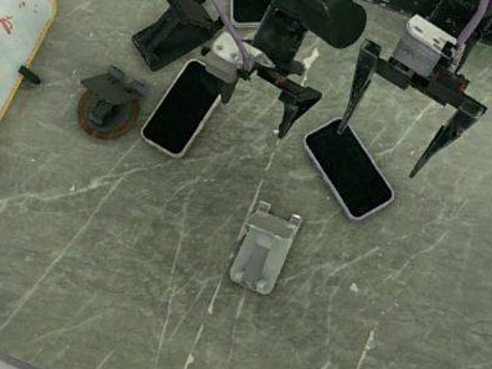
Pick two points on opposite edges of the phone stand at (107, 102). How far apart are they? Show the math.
Real size ≈ 11.3 cm
Edge pixels: (97, 138), (118, 69)
Size in pixels = √((118 - 97)² + (138 - 69)²) = 72 px
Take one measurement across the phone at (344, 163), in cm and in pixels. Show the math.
Real size ≈ 15.1 cm
Edge pixels: (321, 126), (375, 211)
Size in pixels = √((375 - 321)² + (211 - 126)²) = 101 px
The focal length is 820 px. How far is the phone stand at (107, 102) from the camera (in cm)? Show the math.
Distance from the camera = focal length · real size / size in pixels = 820 · 11.3 / 72 = 128.7 cm
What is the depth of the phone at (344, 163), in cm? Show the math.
Distance from the camera = focal length · real size / size in pixels = 820 · 15.1 / 101 = 122.6 cm
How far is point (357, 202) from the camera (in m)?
1.20
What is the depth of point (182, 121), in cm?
124.4
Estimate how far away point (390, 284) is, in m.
1.17
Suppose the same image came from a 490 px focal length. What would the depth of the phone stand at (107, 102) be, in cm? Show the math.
Distance from the camera = focal length · real size / size in pixels = 490 · 11.3 / 72 = 76.9 cm
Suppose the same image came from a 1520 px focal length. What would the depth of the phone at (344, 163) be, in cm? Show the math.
Distance from the camera = focal length · real size / size in pixels = 1520 · 15.1 / 101 = 227.2 cm
